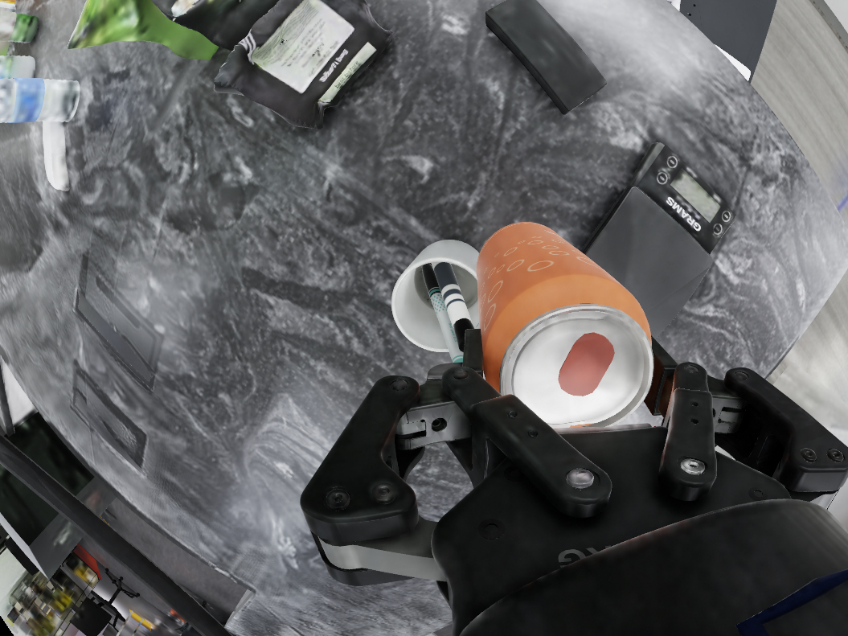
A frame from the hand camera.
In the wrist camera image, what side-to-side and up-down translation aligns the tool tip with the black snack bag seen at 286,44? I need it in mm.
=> 197 millimeters to the left / 195 millimeters up.
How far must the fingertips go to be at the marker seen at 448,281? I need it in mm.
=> Approximately 193 millimeters.
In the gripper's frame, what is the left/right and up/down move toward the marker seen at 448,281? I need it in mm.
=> 62 millimeters to the left / 24 millimeters down.
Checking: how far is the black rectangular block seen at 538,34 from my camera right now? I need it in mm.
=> Approximately 302 millimeters.
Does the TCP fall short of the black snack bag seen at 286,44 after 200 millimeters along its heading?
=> No.
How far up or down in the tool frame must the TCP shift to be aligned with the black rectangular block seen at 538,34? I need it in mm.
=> 207 millimeters up.
